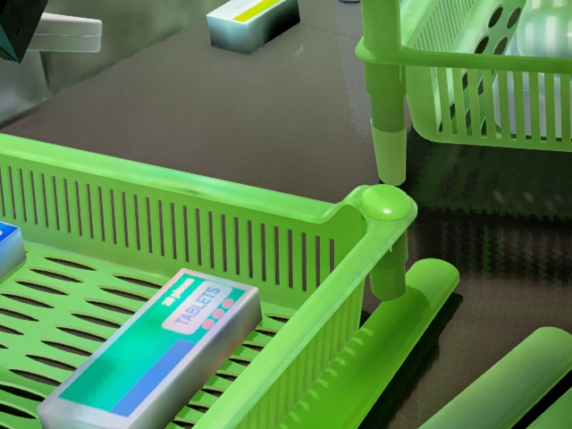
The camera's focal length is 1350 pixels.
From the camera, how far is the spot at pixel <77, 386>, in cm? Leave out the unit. 52.5
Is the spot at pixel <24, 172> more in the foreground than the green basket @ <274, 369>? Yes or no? No.
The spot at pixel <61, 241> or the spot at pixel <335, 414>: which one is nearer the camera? spot at pixel <335, 414>
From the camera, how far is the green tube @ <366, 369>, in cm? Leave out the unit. 51.9
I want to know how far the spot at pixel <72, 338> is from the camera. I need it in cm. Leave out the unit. 58.1
